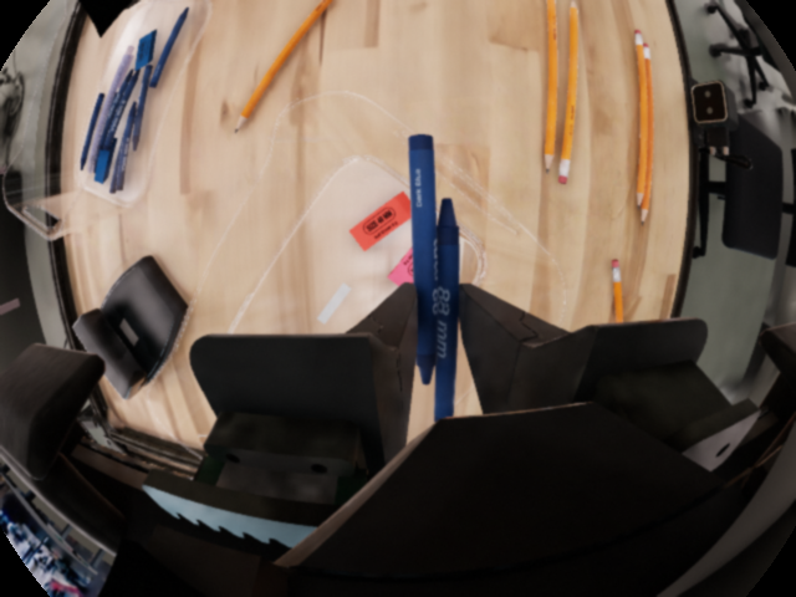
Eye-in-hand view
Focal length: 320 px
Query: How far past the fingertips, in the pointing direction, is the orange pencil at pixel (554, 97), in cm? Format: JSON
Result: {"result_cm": 14.4}
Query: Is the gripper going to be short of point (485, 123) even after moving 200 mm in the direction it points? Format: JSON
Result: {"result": false}
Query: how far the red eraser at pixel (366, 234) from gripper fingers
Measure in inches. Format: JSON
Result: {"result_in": 5.0}
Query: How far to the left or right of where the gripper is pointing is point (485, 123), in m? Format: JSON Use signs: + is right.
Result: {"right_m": 0.052}
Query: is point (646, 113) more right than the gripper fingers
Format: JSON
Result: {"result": true}
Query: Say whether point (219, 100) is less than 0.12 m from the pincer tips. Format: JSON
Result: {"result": false}
